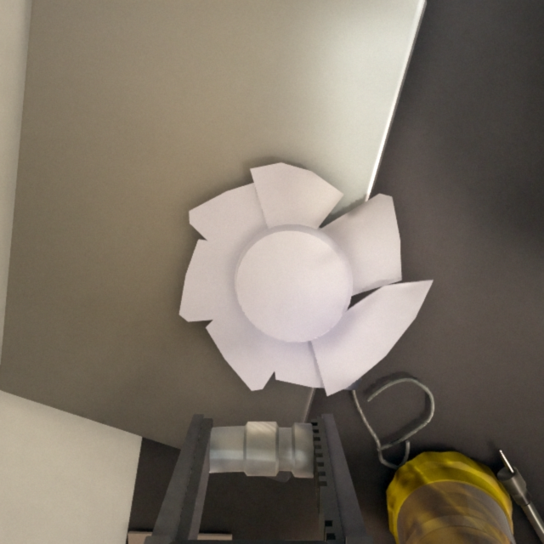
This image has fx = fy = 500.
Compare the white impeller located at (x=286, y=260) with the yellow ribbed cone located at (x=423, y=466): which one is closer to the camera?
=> the white impeller
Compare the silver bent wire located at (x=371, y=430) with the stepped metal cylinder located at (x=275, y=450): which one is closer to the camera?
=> the stepped metal cylinder
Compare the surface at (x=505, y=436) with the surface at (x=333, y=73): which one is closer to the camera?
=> the surface at (x=333, y=73)
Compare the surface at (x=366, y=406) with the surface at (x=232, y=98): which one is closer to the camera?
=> the surface at (x=232, y=98)
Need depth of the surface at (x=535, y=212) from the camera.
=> 20.0 cm
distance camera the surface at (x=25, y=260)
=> 22.7 cm
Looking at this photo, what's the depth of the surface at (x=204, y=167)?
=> 20.1 cm
